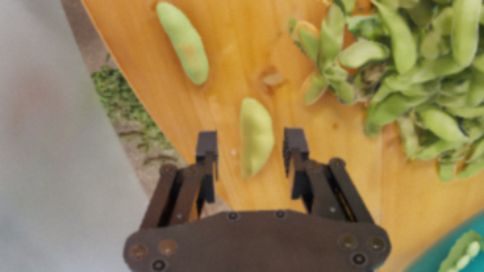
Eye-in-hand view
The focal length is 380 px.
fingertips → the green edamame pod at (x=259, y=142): 18 millimeters
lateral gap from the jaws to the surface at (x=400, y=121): Right by 80 millimeters
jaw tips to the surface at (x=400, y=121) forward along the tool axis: 9 millimeters
